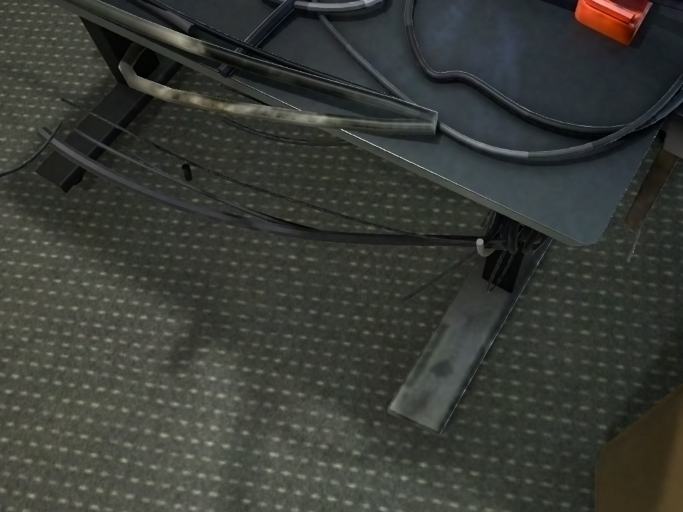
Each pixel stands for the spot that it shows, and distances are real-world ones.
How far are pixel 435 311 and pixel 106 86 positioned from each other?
0.868 metres

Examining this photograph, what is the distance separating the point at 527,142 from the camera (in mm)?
393

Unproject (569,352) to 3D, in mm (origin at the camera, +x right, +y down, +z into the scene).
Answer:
(373, 158, 1071)

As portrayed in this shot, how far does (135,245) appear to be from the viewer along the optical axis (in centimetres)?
123.7

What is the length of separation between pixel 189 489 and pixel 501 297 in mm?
581

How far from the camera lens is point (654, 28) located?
0.423 meters

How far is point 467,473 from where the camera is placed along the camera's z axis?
1004 mm

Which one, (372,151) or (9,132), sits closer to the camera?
(372,151)

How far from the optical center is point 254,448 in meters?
1.050

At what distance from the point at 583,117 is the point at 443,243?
0.223 meters

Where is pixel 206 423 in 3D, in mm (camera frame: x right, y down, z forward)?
(-222, 274, 1075)

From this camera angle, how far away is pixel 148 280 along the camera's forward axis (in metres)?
1.202

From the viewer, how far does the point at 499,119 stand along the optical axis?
402 mm

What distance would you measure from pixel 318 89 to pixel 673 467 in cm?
48.3

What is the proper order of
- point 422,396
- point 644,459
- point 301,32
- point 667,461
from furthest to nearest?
point 422,396, point 644,459, point 667,461, point 301,32

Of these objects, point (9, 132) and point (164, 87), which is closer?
point (164, 87)

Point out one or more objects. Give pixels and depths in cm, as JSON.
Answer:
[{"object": "wire", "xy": [209, 171], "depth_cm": 61.6}, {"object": "desk cord", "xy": [413, 43], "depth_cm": 42.8}]

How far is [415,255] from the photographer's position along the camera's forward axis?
1175 mm
